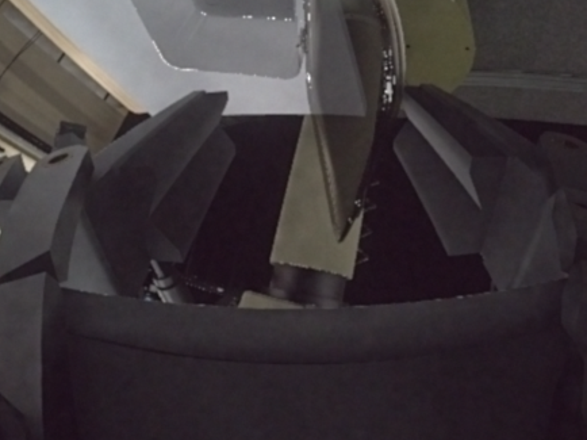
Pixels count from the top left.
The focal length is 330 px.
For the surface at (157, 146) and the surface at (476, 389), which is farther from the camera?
The surface at (157, 146).
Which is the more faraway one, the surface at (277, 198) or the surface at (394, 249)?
The surface at (277, 198).
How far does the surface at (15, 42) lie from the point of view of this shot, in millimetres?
991 mm.
